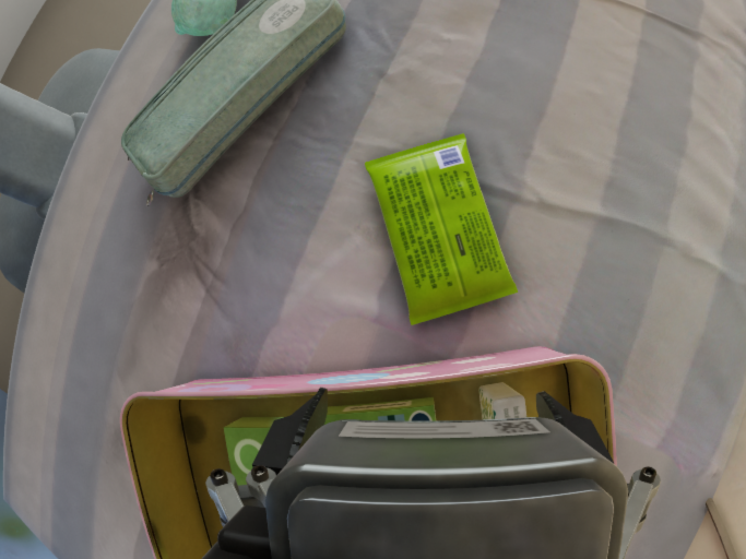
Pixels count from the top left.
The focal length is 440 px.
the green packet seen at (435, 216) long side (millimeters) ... 109
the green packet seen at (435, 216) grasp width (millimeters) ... 63
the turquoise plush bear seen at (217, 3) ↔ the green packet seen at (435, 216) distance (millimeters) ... 238
